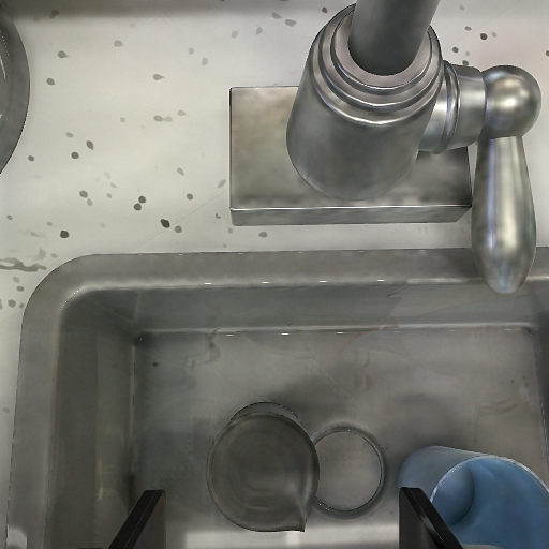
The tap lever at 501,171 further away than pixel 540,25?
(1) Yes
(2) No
2
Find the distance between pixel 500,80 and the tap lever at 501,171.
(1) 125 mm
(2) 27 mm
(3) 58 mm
2
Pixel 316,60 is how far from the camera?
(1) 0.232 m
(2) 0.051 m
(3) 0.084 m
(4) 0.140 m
4
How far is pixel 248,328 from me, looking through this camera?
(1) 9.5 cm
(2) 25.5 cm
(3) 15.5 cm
2
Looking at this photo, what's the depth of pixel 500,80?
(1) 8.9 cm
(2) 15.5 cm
2
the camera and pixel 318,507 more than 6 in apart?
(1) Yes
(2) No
1
